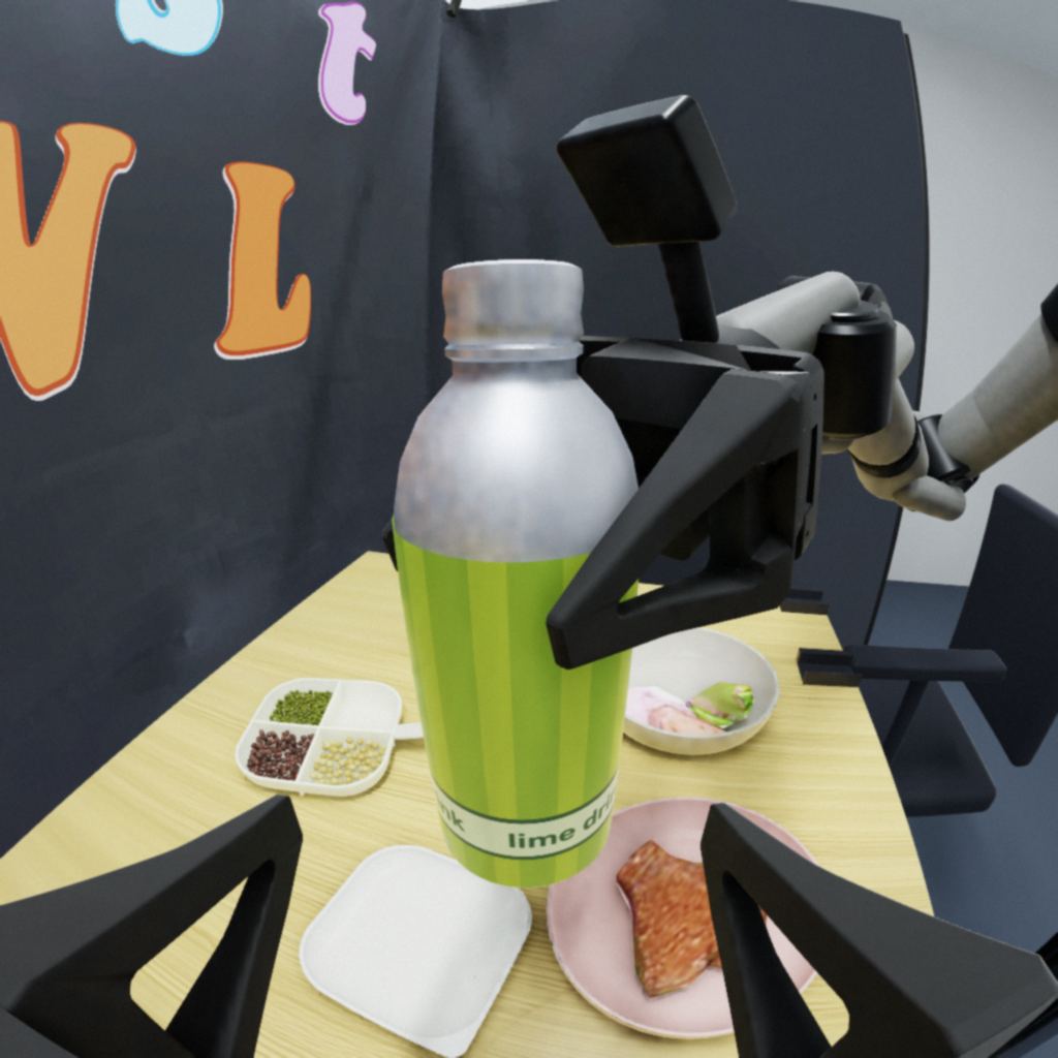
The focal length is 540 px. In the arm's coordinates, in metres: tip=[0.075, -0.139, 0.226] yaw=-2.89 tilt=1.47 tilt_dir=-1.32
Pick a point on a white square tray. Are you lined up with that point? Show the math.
White square tray: at (432, 948)
Going straight down, the gripper lands: below the picture
Gap right in the picture ≈ -0.060 m
Gap up in the picture ≈ 0.092 m
Picture right, in the arm's axes = (cos(yaw), sin(yaw)) = (cos(-2.89), sin(-2.89)) = (-0.969, -0.249)
Picture up, in the arm's axes = (-sin(yaw), cos(yaw)) = (0.249, -0.969)
Move = gap right · picture right + gap up · picture up = -0.060 · (-0.969, -0.249) + 0.092 · (0.249, -0.969) = (0.081, -0.074) m
Target = tip + move = (0.075, -0.139) + (0.081, -0.074) = (0.156, -0.213) m
Length of the move = √(0.081² + (-0.074)²) = 0.110 m
Lined up (within 0.02 m)? 0.110 ≥ 0.02, so no
